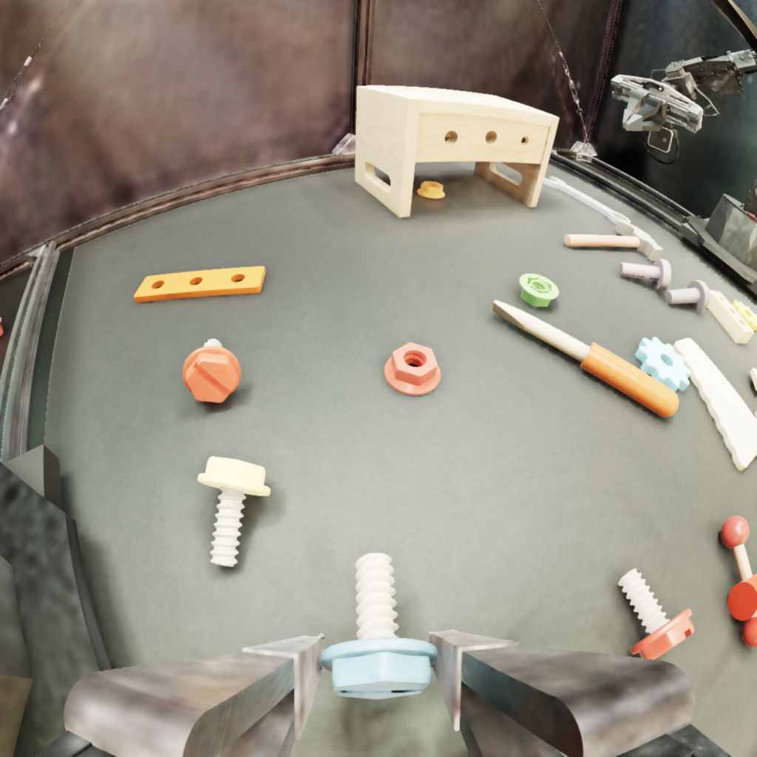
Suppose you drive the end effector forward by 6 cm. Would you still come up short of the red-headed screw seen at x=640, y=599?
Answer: No.
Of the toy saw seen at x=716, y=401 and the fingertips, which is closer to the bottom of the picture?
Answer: The fingertips.
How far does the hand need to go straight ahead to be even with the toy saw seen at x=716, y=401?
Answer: Roughly 11.3 cm.
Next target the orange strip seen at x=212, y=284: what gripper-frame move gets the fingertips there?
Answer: Left 12.8 cm, up 17.0 cm, forward 15.4 cm.
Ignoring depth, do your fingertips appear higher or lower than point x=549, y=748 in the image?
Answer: Higher.
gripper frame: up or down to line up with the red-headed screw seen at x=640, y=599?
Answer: Down.
